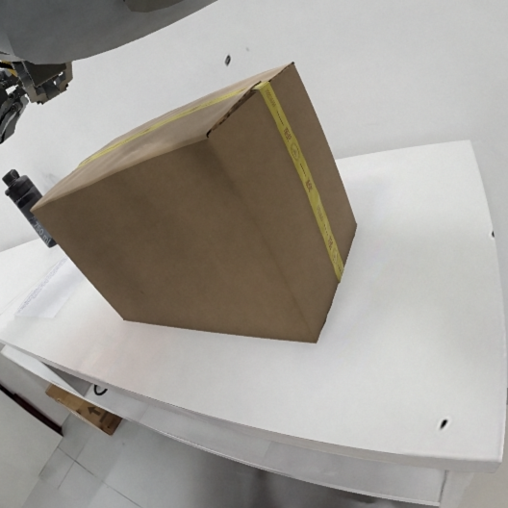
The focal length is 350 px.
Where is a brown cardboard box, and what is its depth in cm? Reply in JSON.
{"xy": [174, 249], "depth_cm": 26.3}
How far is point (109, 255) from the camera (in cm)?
32.1
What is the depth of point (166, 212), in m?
0.234
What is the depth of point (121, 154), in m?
0.259
